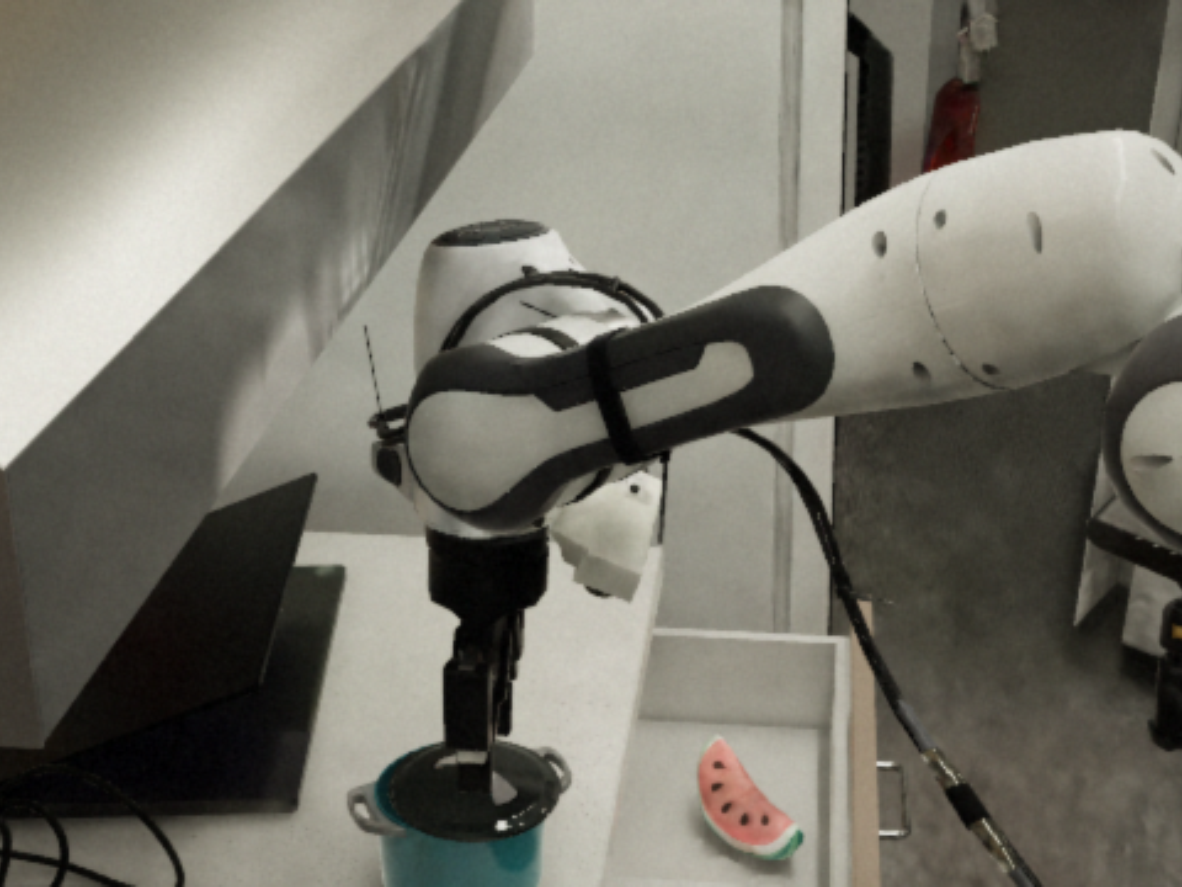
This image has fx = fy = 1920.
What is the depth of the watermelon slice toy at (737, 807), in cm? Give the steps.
Actual size ≈ 11.5 cm
Endpoints: (697, 761), (782, 859)
Size in pixels = √((782 - 697)² + (859 - 761)²) = 130 px
Depth = focal length · actual size / size in pixels = 1920 · 11.5 / 130 = 169.8 cm
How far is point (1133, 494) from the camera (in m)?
0.793
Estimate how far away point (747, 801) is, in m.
1.612
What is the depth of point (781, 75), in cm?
168.3
